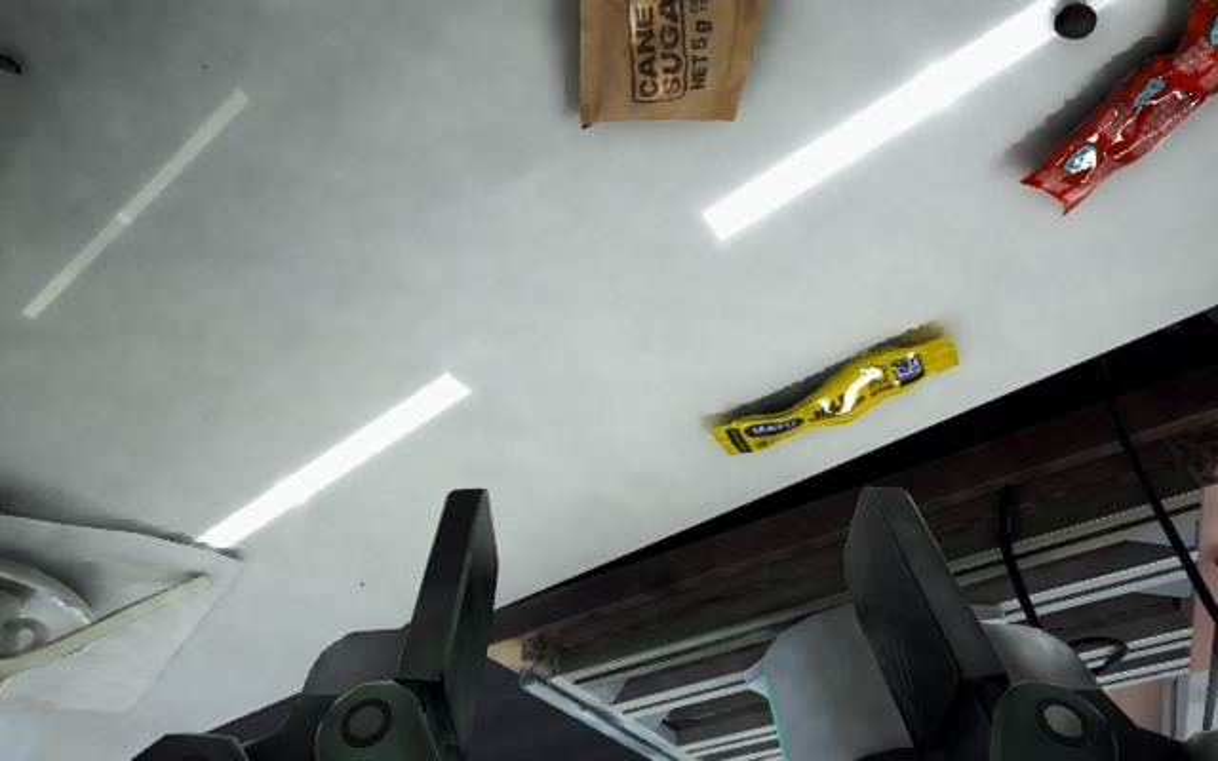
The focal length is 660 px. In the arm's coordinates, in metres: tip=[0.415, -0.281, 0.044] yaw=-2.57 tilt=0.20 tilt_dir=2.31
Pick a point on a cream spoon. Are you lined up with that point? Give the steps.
Cream spoon: at (90, 630)
Where the gripper would land: (633, 176)
Gap right in the picture ≈ -0.284 m
Gap up in the picture ≈ -0.235 m
Picture right, in the arm's axes = (cos(yaw), sin(yaw)) = (cos(-2.57), sin(-2.57)) = (-0.841, -0.541)
Picture up, in the arm's axes = (-sin(yaw), cos(yaw)) = (0.541, -0.841)
Move = gap right × picture right + gap up × picture up = -0.284 × (-0.841, -0.541) + (-0.235) × (0.541, -0.841) = (0.112, 0.351) m
New position = tip + move = (0.415, -0.281) + (0.112, 0.351) = (0.527, 0.070) m
Length of the move = √(0.112² + 0.351²) = 0.368 m
Lined up (within 0.02 m)? 0.368 ≥ 0.02, so no
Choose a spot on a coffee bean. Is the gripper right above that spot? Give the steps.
Coffee bean: at (1076, 23)
Where the gripper would land: (633, 176)
Gap right in the picture ≈ 0.122 m
Gap up in the picture ≈ 0.047 m
Picture right, in the arm's axes = (cos(yaw), sin(yaw)) = (cos(-2.57), sin(-2.57)) = (-0.841, -0.541)
Picture up, in the arm's axes = (-sin(yaw), cos(yaw)) = (0.541, -0.841)
Move = gap right × picture right + gap up × picture up = 0.122 × (-0.841, -0.541) + 0.047 × (0.541, -0.841) = (-0.077, -0.106) m
New position = tip + move = (0.415, -0.281) + (-0.077, -0.106) = (0.338, -0.387) m
Length of the move = √((-0.077)² + (-0.106)²) = 0.131 m
Lined up (within 0.02 m)? 0.131 ≥ 0.02, so no
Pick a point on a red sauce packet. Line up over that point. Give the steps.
Red sauce packet: at (1158, 96)
Where the gripper would land: (633, 176)
Gap right in the picture ≈ 0.156 m
Gap up in the picture ≈ 0.028 m
Picture right, in the arm's axes = (cos(yaw), sin(yaw)) = (cos(-2.57), sin(-2.57)) = (-0.841, -0.541)
Picture up, in the arm's axes = (-sin(yaw), cos(yaw)) = (0.541, -0.841)
Move = gap right × picture right + gap up × picture up = 0.156 × (-0.841, -0.541) + 0.028 × (0.541, -0.841) = (-0.116, -0.108) m
New position = tip + move = (0.415, -0.281) + (-0.116, -0.108) = (0.299, -0.389) m
Length of the move = √((-0.116)² + (-0.108)²) = 0.158 m
Lined up to begin with (within 0.02 m)? 0.158 ≥ 0.02, so no
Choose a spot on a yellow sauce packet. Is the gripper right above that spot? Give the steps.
Yellow sauce packet: at (849, 398)
Where the gripper would land: (633, 176)
Gap right in the picture ≈ 0.095 m
Gap up in the picture ≈ -0.099 m
Picture right, in the arm's axes = (cos(yaw), sin(yaw)) = (cos(-2.57), sin(-2.57)) = (-0.841, -0.541)
Picture up, in the arm's axes = (-sin(yaw), cos(yaw)) = (0.541, -0.841)
Move = gap right × picture right + gap up × picture up = 0.095 × (-0.841, -0.541) + (-0.099) × (0.541, -0.841) = (-0.133, 0.032) m
New position = tip + move = (0.415, -0.281) + (-0.133, 0.032) = (0.282, -0.249) m
Length of the move = √((-0.133)² + 0.032²) = 0.137 m
Lined up (within 0.02 m)? 0.137 ≥ 0.02, so no
